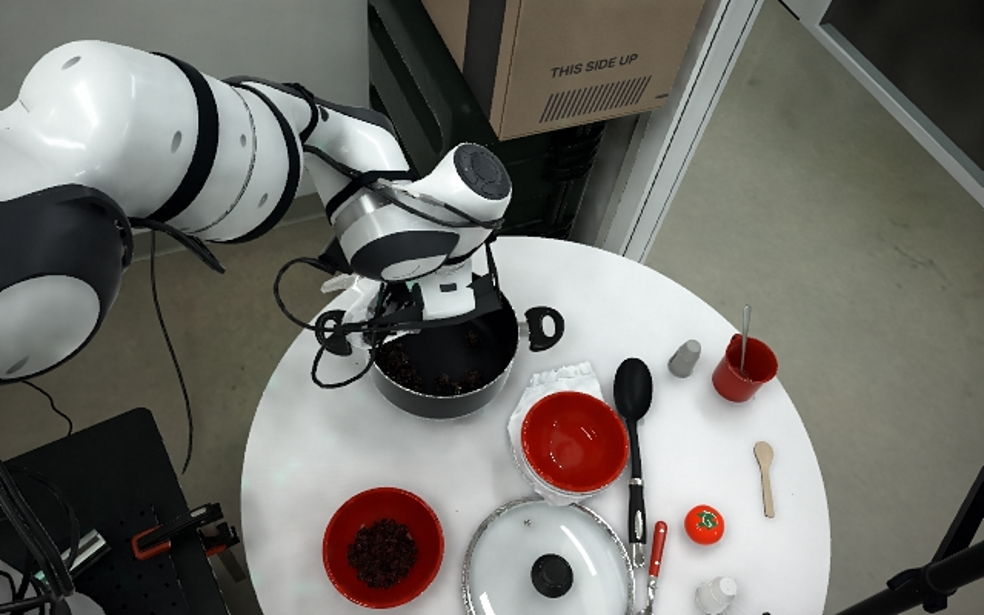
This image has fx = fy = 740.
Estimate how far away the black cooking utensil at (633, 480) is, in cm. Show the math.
Actual span ≈ 34.0 cm
Edge pixels: (633, 358), (633, 568)
Span in the image = 568 - 358 = 210 px
Depth = focal length · actual span / span in the image = 740 · 34.0 / 210 = 119.8 cm
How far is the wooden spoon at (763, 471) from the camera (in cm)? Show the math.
Actual span ≈ 12.3 cm
Edge pixels: (763, 441), (764, 514)
Span in the image = √((764 - 763)² + (514 - 441)²) = 73 px
Depth = focal length · actual span / span in the image = 740 · 12.3 / 73 = 124.7 cm
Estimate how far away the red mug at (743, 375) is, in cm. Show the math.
Actual span ≈ 11.3 cm
Edge pixels: (730, 400), (761, 341)
Span in the image = √((761 - 730)² + (400 - 341)²) = 67 px
Depth = focal length · actual span / span in the image = 740 · 11.3 / 67 = 124.8 cm
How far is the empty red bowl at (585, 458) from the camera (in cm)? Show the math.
Actual span ≈ 16.3 cm
Edge pixels: (535, 402), (613, 480)
Span in the image = √((613 - 535)² + (480 - 402)²) = 110 px
Depth = focal length · actual span / span in the image = 740 · 16.3 / 110 = 109.7 cm
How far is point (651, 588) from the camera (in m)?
1.067
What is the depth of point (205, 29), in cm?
167.3
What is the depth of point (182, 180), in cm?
45.5
